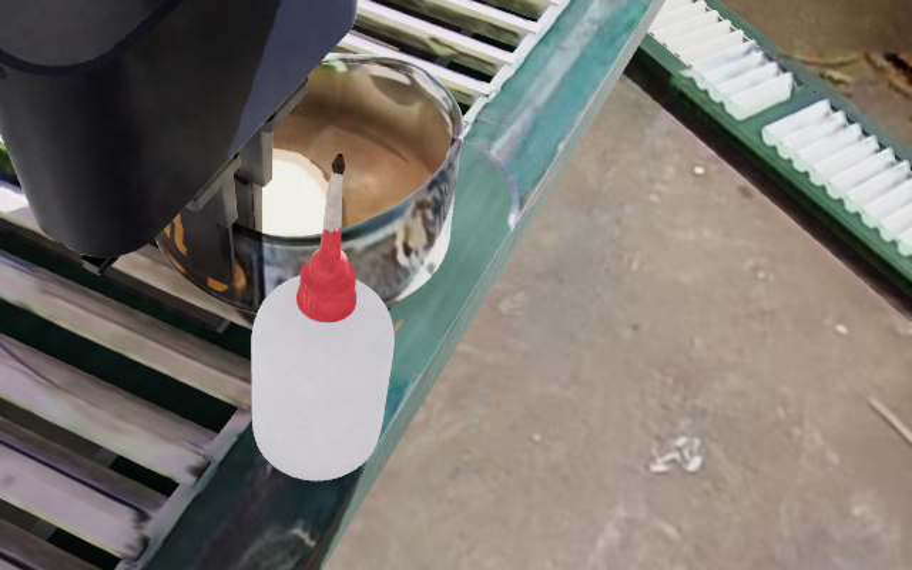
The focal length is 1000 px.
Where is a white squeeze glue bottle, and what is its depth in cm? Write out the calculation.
Position in the image: (344, 406)
Opposite edges: (252, 373), (388, 384)
Size in the image = √((388 - 252)² + (384 - 373)²) = 136 px
Physical size ≈ 5.3 cm
Depth = focal length · physical size / size in the image = 1000 · 5.3 / 136 = 39.0 cm
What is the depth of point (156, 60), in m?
0.275
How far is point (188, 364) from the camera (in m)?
0.452
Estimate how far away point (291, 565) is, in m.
0.397
